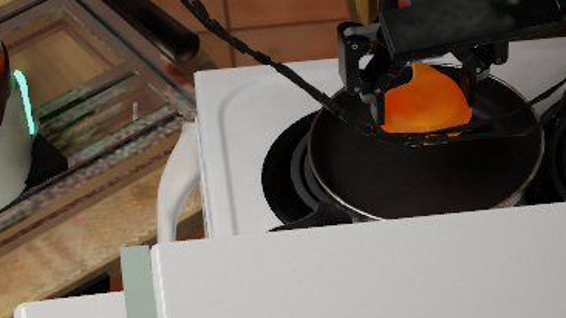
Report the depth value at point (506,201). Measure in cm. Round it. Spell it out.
Two hundred twenty-two centimetres.

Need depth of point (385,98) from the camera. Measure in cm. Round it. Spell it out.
Two hundred twenty-three centimetres.

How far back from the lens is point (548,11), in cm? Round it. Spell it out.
Two hundred seven centimetres.

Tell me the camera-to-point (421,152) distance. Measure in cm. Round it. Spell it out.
Two hundred thirty-two centimetres.

